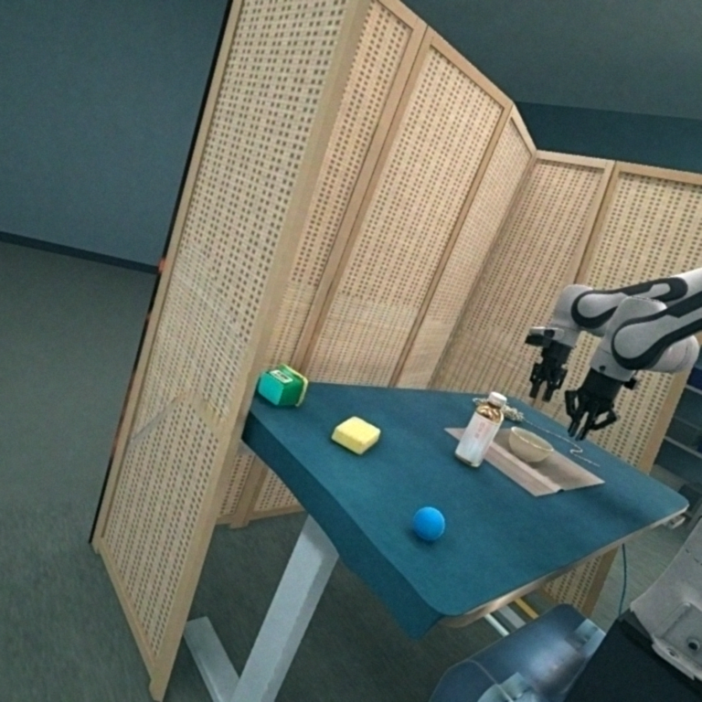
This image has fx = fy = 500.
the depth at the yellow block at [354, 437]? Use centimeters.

100.1 centimeters

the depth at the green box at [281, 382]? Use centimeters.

106.9 centimeters

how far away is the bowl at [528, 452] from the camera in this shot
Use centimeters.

132.3 centimeters

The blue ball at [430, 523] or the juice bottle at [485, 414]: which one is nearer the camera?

the blue ball

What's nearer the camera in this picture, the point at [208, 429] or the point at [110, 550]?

the point at [208, 429]

